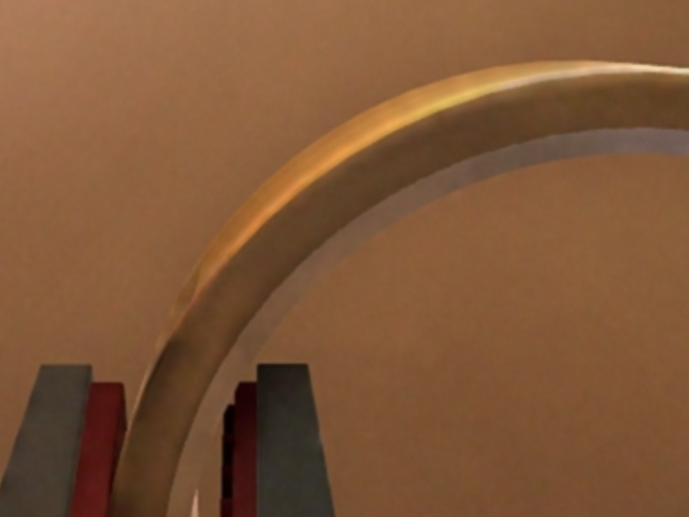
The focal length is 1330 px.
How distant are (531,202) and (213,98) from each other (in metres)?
0.04

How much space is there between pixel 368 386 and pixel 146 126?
0.139 feet

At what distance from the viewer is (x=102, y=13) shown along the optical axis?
15.7 cm

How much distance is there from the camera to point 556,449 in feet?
0.56

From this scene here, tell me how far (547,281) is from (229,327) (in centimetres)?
6.8

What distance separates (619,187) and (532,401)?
0.094 feet

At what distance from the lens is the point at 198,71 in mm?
159

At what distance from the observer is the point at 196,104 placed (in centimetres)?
16.0

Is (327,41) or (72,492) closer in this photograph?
(72,492)

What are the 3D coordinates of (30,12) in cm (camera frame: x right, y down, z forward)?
(-3.8, -3.0, 15.6)

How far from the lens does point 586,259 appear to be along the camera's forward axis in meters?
0.17

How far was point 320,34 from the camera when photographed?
0.16m

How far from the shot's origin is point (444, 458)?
0.17m

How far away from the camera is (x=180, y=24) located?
15.8 cm

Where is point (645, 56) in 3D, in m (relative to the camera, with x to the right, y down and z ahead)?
(0.036, -0.025, 0.162)

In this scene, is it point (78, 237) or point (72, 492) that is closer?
point (72, 492)

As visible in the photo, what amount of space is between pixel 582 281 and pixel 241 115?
47 millimetres

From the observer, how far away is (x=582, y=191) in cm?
16.5

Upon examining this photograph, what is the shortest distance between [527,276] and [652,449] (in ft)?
0.09

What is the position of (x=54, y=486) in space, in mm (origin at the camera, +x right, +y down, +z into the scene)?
(-24, 19, 108)
